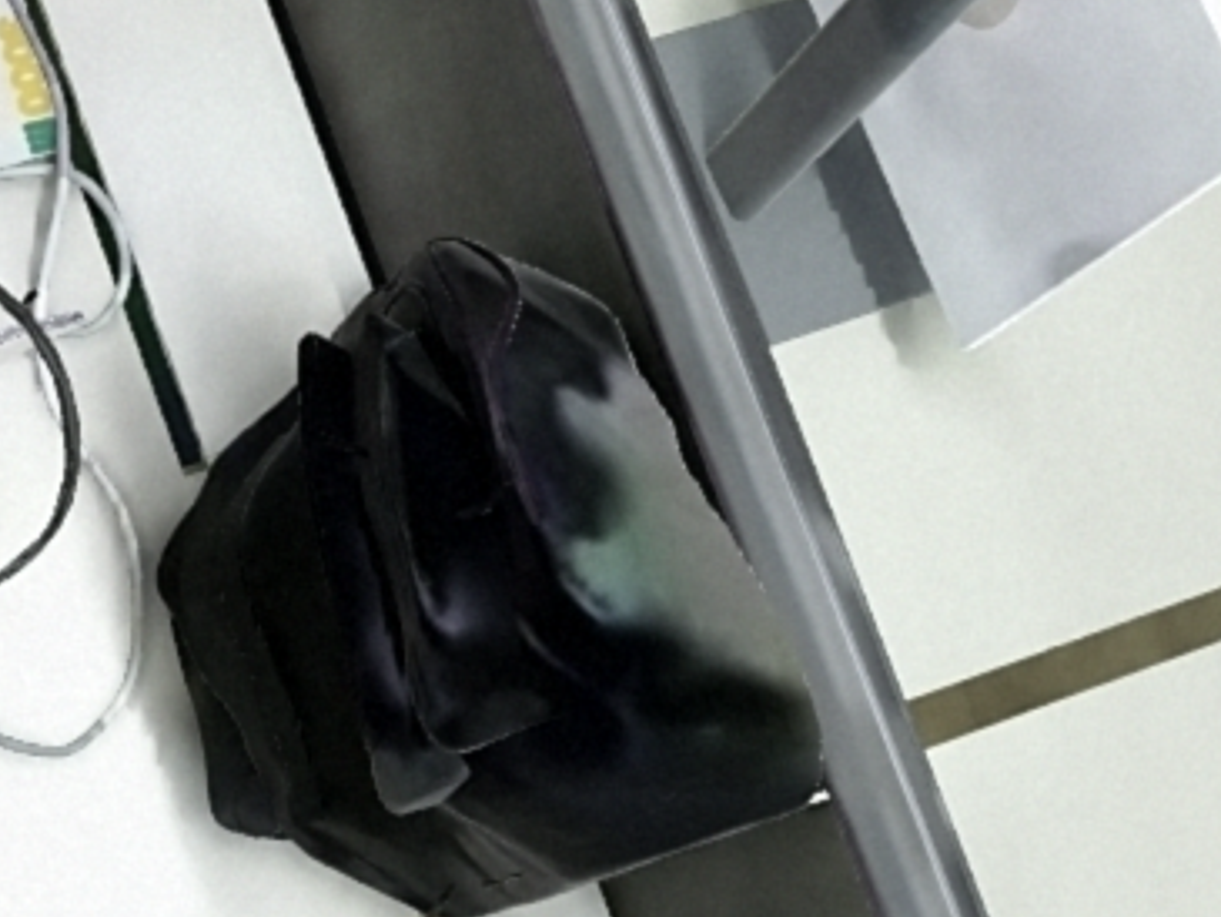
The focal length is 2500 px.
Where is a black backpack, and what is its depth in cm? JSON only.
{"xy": [426, 580], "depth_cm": 126.2}
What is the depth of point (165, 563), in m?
1.64
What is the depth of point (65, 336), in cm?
166.9
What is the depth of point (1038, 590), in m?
1.79
